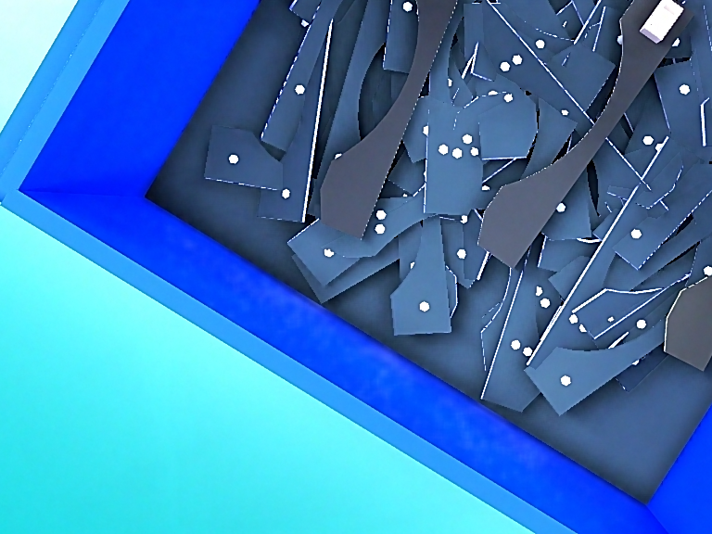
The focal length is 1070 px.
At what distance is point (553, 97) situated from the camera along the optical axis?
0.199 meters

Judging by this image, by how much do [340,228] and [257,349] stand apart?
0.058m

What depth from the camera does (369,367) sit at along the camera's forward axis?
174 mm

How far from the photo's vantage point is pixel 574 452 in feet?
0.690

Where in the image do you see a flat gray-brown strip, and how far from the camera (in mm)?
(359, 173), 198 mm

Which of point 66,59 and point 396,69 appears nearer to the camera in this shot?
point 66,59

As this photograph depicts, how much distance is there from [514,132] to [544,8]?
0.079 ft

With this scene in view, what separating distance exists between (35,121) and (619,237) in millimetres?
109

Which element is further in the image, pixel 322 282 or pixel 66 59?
pixel 322 282

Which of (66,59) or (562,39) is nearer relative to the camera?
(66,59)

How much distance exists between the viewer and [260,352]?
0.144 metres

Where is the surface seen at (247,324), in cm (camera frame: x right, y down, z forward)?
(-1.5, 0.8, 14.9)

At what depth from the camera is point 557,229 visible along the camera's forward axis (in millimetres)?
202

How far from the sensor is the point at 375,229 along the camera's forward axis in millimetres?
202

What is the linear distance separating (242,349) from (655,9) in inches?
4.02

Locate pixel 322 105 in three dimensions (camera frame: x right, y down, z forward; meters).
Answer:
(-0.007, -0.031, 0.208)

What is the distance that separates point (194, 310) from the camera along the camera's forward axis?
14.4 centimetres

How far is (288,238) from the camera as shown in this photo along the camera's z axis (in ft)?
0.692
